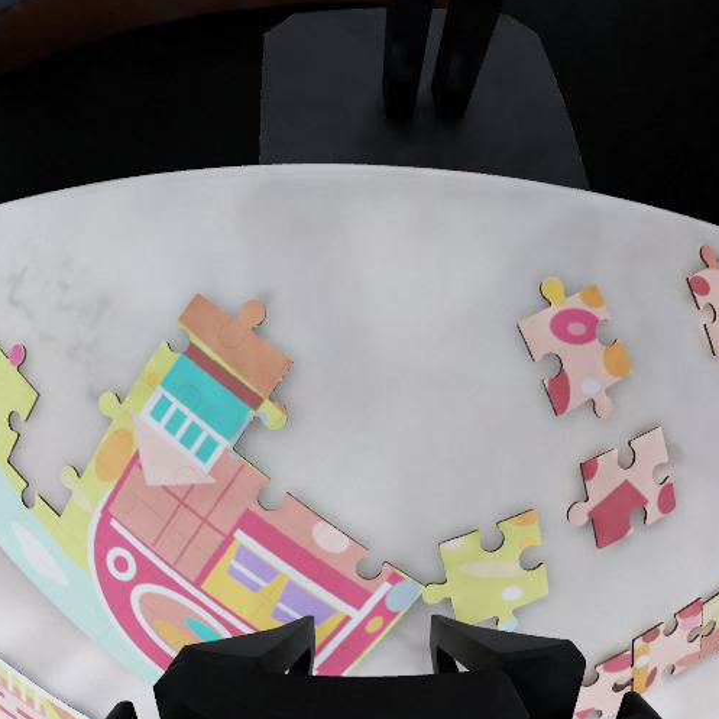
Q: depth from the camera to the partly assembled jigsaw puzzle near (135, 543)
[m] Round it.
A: 0.17 m.
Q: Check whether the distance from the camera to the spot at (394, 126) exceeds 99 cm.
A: No.
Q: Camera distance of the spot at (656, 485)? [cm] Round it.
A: 17 cm.
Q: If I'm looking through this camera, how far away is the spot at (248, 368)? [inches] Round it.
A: 7 in.
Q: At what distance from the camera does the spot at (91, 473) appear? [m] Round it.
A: 0.18 m.
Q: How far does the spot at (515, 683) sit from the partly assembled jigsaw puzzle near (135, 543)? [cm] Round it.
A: 18 cm.
